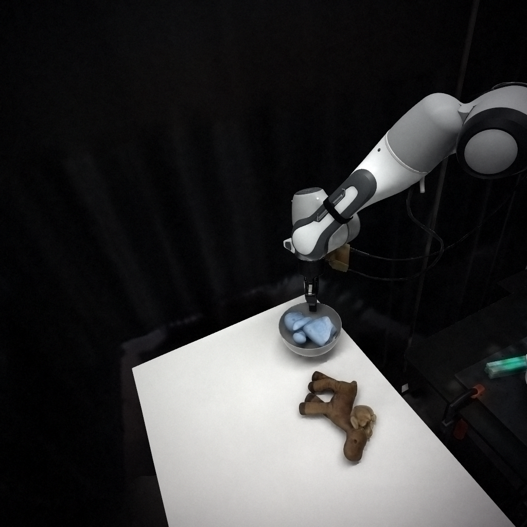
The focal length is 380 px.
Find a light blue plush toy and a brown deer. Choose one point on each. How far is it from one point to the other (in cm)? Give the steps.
Light blue plush toy: pixel (318, 333), depth ≈ 99.7 cm
Brown deer: pixel (359, 431), depth ≈ 82.8 cm
Difference across the image ≈ 19.2 cm
Depth difference = 99.7 - 82.8 = 16.9 cm
Distance = √(difference across the image² + depth difference²) = √(19.2² + 16.9²) = 25.6 cm
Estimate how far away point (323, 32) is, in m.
1.01
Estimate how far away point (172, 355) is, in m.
1.13
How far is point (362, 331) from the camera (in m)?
1.87
